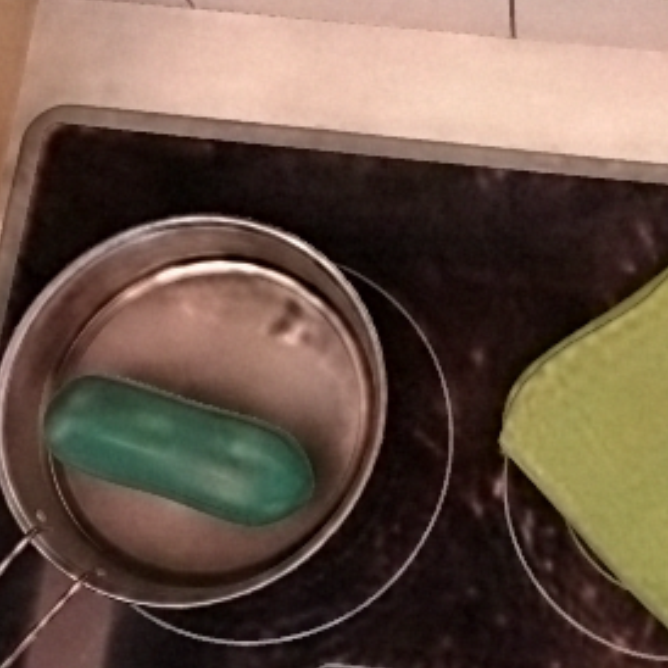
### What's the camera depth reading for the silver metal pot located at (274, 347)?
363 millimeters.

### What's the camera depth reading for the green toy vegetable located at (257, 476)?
328 millimeters.

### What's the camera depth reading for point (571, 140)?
370 millimeters.

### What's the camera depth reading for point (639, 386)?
341 millimeters.

